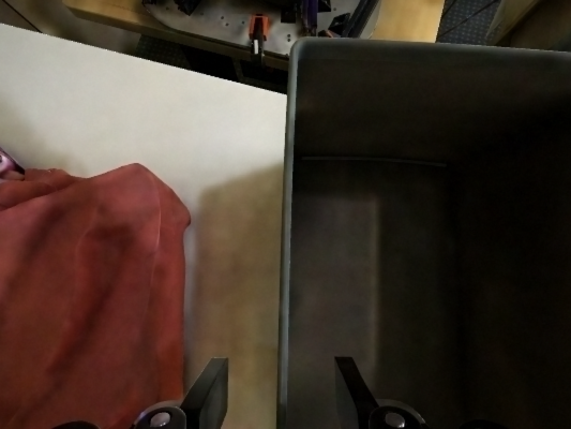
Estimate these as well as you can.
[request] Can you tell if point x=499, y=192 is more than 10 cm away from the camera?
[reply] Yes
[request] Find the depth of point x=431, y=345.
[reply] About 20.2 cm
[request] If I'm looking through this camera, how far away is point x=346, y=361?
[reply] About 10.0 cm
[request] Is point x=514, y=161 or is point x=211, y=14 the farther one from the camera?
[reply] Point x=211, y=14
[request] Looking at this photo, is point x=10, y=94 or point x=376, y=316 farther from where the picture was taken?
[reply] Point x=10, y=94
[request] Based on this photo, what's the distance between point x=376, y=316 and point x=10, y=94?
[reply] About 39.2 cm
